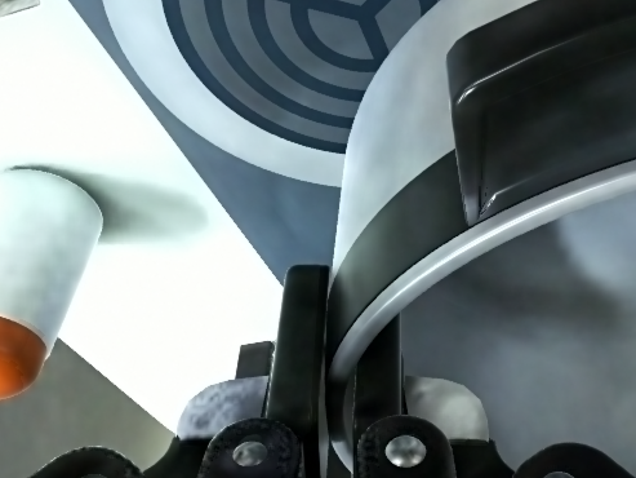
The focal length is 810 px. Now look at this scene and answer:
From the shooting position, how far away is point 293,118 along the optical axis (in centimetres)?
20.7

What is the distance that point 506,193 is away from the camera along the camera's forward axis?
0.295 ft

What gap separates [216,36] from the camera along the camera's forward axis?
0.621 feet

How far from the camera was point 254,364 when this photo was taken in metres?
0.289

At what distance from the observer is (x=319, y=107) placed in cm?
20.4

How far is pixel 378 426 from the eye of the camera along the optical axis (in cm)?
10.3

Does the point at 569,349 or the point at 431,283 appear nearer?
the point at 431,283

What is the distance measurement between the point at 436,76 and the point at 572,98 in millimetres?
40

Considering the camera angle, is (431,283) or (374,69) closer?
(431,283)

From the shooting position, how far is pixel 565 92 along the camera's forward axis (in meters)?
0.079

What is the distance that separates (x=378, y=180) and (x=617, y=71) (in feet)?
0.157

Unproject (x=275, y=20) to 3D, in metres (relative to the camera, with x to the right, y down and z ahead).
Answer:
(-0.010, -0.050, 0.184)

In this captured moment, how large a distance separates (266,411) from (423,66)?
0.183 ft

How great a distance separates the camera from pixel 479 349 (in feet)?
0.628

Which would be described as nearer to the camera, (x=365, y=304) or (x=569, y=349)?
(x=365, y=304)

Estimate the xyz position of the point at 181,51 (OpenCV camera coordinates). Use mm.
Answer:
(-32, -44, 193)

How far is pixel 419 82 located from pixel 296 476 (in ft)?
0.194

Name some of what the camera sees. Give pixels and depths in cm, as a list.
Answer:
- white shaker (14, 277): 21.1 cm
